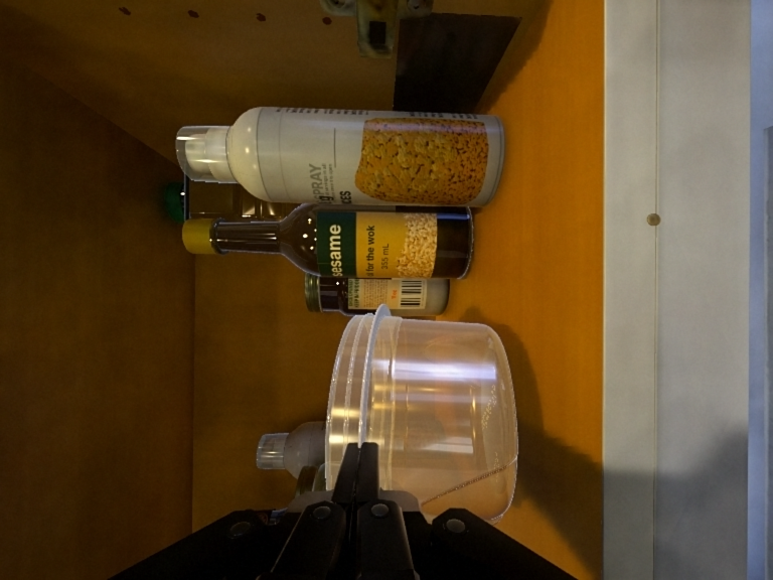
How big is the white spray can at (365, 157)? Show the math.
True span ≈ 19.3 cm
Opposite edges: (176, 151), (504, 162)
Span in pixels = √((504 - 176)² + (162 - 151)²) = 328 px
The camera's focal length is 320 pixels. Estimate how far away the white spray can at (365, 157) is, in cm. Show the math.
Depth = focal length · true span / span in pixels = 320 · 19.3 / 328 = 18.8 cm
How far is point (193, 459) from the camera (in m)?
0.371
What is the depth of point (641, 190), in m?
0.106
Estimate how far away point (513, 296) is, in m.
0.174
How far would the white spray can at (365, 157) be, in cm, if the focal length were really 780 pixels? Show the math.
Depth = focal length · true span / span in pixels = 780 · 19.3 / 328 = 45.9 cm
